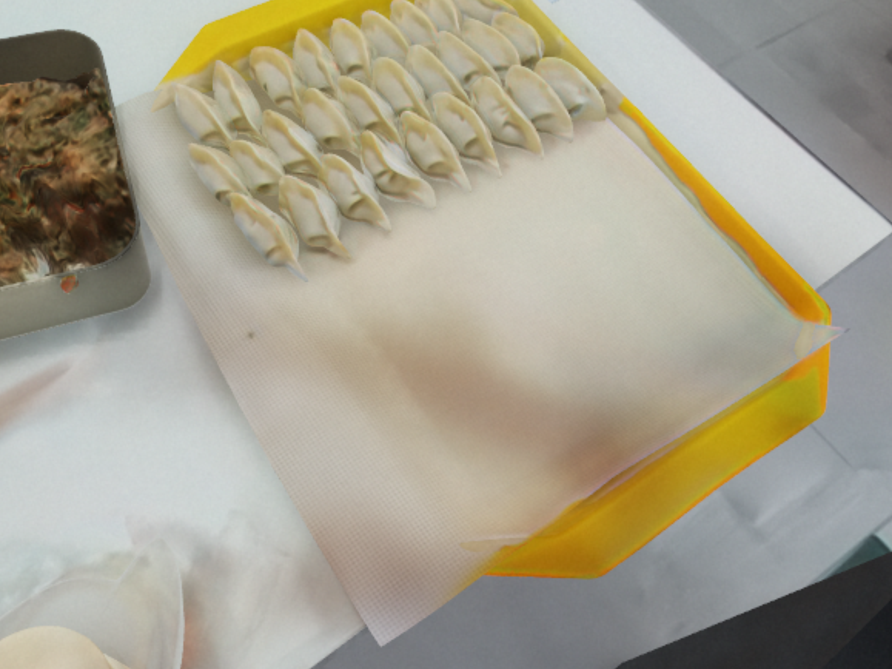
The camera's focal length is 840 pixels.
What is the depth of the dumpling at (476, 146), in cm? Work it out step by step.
True size ≈ 6.9 cm
Edge pixels: (436, 93), (500, 177)
Size in the image = √((500 - 436)² + (177 - 93)²) = 106 px
Depth = focal length × true size / size in the image = 840 × 6.9 / 106 = 54.7 cm
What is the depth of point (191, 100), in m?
0.530
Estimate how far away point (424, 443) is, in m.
0.453
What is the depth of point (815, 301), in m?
0.502
